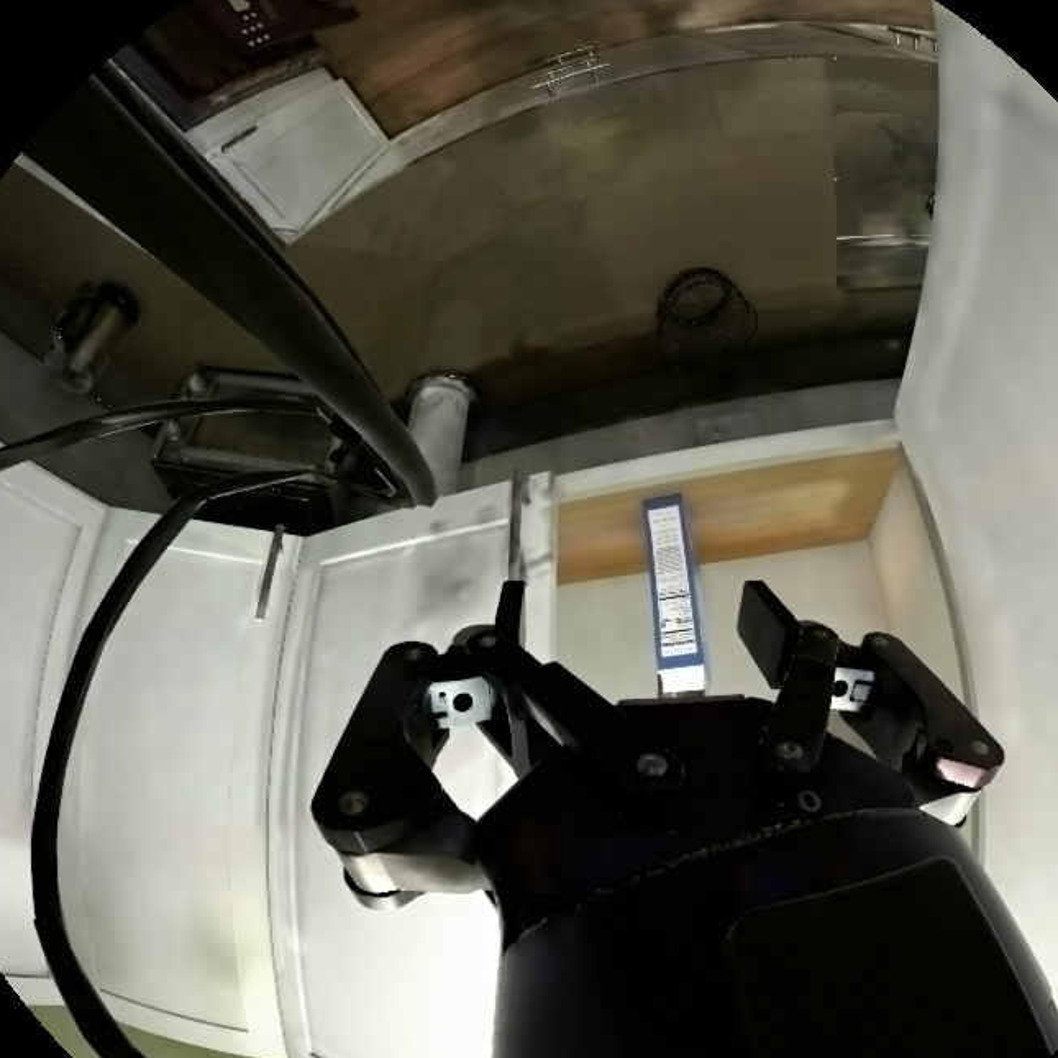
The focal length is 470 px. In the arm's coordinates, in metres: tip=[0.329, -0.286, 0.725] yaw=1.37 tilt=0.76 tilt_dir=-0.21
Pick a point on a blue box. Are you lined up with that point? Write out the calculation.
Blue box: at (670, 553)
Where the gripper would land if lowered vertically: (579, 114)
Gap right in the image ≈ 0.107 m
Gap up in the image ≈ -0.336 m
Image right, in the arm's axes = (cos(yaw), sin(yaw)) = (cos(1.37), sin(1.37)) = (0.199, 0.980)
Image up, in the arm's axes = (-sin(yaw), cos(yaw)) = (-0.980, 0.199)
Move = gap right × image right + gap up × image up = 0.107 × (0.199, 0.980) + (-0.336) × (-0.980, 0.199) = (0.351, 0.038) m
Goal = tip + move = (0.329, -0.286) + (0.351, 0.038) = (0.680, -0.248) m
Length of the move = √(0.351² + 0.038²) = 0.353 m
Lined up (within 0.02 m)? 0.353 ≥ 0.02, so no
